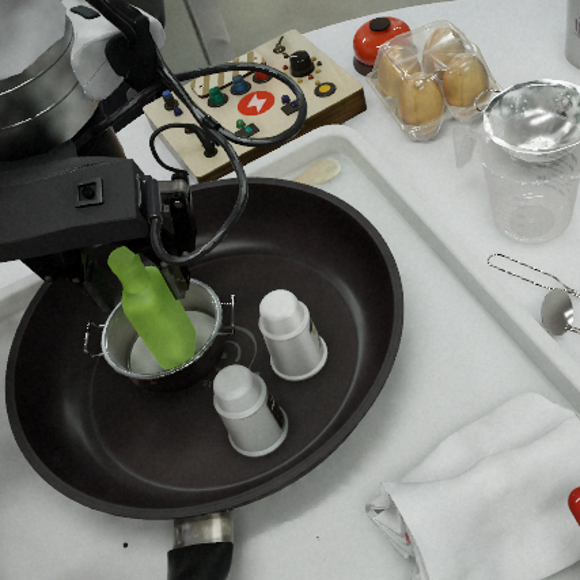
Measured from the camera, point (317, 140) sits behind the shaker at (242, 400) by 22.5 cm.
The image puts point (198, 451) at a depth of 58.6 cm.
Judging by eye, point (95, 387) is 64.9 cm from the camera.
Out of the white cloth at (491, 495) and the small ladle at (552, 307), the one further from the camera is the small ladle.
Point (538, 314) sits 60.0 cm from the camera.
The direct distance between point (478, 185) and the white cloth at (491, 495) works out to 34.2 cm.
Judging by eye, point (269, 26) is 231.4 cm from the camera.
